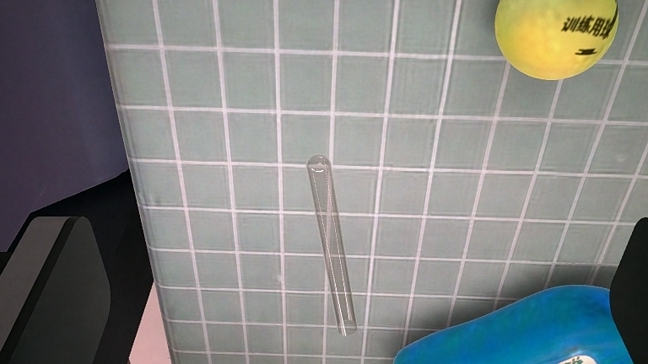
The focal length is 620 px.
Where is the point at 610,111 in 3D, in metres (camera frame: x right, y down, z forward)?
(0.200, -0.049, 0.433)

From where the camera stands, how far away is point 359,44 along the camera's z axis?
1.334 ft

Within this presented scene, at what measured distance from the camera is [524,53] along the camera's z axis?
1.132 ft

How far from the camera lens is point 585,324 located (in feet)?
1.600

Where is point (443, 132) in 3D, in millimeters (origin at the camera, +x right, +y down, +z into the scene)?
(86, -36, 448)

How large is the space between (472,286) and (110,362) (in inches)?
16.32

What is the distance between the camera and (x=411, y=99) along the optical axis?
43.2 cm

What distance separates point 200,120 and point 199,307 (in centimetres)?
20.7

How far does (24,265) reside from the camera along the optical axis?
8.4 cm

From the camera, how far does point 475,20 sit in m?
0.395

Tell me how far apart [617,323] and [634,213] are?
0.434m

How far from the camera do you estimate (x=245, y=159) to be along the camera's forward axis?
0.467 meters

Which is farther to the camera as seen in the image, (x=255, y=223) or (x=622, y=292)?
(x=255, y=223)

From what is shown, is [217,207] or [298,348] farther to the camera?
[298,348]

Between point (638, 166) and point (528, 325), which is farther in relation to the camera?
point (528, 325)

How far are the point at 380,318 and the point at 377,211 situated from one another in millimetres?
132

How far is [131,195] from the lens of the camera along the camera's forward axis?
78.6 cm

